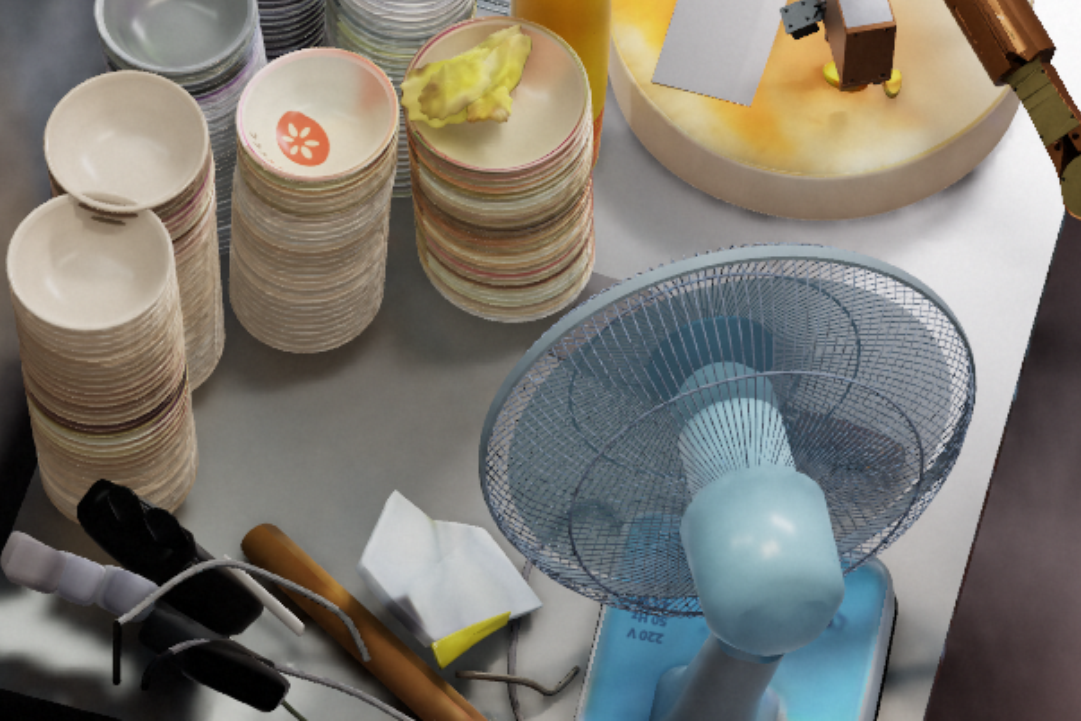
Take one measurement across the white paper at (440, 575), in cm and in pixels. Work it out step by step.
True span ~ 13.7 cm
Opposite edges: (384, 506), (489, 634)
Span in the image = sqrt((489 - 384)**2 + (634 - 506)**2) = 166 px
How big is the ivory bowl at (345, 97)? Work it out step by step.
True span ~ 13.2 cm
Opposite edges: (237, 114), (397, 114)
Span in the image = 397 - 237 = 160 px
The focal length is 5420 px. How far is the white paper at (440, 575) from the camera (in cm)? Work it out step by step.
Depth = focal length * true span / span in the image = 5420 * 13.7 / 166 = 447.3 cm
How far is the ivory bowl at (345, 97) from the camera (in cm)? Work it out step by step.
Depth = focal length * true span / span in the image = 5420 * 13.2 / 160 = 447.1 cm
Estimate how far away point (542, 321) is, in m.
4.677
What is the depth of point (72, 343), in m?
4.288
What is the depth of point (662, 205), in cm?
474.1
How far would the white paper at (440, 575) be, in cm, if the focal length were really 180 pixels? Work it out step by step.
Depth = focal length * true span / span in the image = 180 * 13.7 / 166 = 14.9 cm
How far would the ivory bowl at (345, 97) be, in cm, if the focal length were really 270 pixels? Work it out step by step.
Depth = focal length * true span / span in the image = 270 * 13.2 / 160 = 22.3 cm
